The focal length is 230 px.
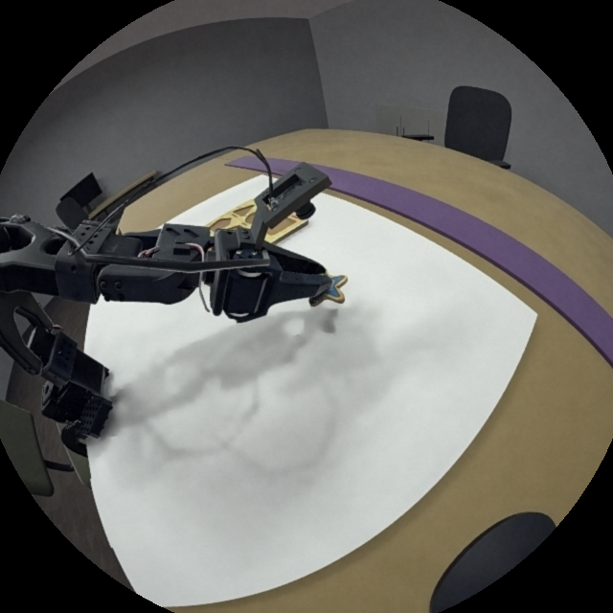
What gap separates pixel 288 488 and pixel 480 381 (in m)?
0.180

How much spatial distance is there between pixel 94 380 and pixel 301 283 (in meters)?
0.255

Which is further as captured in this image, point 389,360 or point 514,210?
point 514,210

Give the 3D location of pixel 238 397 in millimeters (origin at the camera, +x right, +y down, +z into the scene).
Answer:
(-60, 81, 186)

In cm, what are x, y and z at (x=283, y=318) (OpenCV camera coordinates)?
(-2.4, 1.2, 23.5)

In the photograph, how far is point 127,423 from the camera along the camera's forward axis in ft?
0.590

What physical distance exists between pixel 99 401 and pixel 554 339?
57.0cm

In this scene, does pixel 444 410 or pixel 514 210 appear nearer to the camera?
pixel 444 410

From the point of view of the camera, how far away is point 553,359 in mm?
153

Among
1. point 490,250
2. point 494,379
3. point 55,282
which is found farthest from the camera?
point 490,250

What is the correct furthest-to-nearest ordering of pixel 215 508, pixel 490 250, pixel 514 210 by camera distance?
pixel 514 210, pixel 490 250, pixel 215 508

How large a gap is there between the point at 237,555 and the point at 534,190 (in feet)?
3.477

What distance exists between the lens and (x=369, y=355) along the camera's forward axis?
0.193 m

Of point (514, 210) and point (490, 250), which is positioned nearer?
point (490, 250)

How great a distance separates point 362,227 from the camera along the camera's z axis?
0.317 m

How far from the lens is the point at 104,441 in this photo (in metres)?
0.169

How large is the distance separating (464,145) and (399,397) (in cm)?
167.7

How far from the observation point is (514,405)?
0.144 meters

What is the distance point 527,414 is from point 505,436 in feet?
0.123

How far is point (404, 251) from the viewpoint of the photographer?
0.270 m

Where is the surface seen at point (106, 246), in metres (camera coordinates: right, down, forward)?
(-0.127, -0.038, 0.104)

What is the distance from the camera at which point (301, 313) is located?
0.772ft

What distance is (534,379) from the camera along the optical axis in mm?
150
